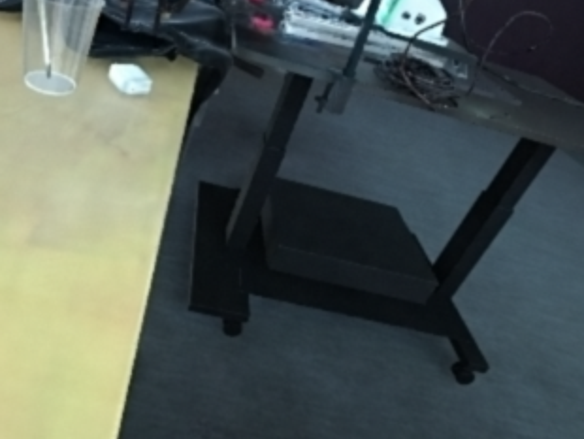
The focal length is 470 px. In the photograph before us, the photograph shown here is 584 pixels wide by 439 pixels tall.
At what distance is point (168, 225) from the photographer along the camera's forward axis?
149.9cm

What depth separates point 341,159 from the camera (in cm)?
240.7

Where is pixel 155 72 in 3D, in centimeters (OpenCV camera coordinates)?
(-20.6, -22.0, 66.3)

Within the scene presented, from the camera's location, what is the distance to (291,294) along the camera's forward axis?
1.324 metres

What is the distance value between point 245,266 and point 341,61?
0.646m

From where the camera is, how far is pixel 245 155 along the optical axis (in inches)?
81.12

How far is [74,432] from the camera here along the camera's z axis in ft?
0.842

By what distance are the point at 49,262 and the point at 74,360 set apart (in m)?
0.081

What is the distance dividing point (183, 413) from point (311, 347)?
414 millimetres

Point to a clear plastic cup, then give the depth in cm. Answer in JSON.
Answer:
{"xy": [68, 14], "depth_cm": 43.8}

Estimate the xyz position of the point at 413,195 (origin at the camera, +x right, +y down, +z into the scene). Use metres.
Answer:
(0.548, -0.137, 2.382)

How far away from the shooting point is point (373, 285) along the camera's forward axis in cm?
144.8

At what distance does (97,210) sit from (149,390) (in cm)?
78.5

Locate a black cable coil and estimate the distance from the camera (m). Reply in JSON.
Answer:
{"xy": [436, 83], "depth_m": 0.854}

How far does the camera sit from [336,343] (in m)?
1.413

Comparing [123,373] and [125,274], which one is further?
[125,274]

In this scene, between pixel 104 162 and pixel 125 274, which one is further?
pixel 104 162

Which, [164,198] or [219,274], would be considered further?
[219,274]

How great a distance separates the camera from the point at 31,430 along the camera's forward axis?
247mm
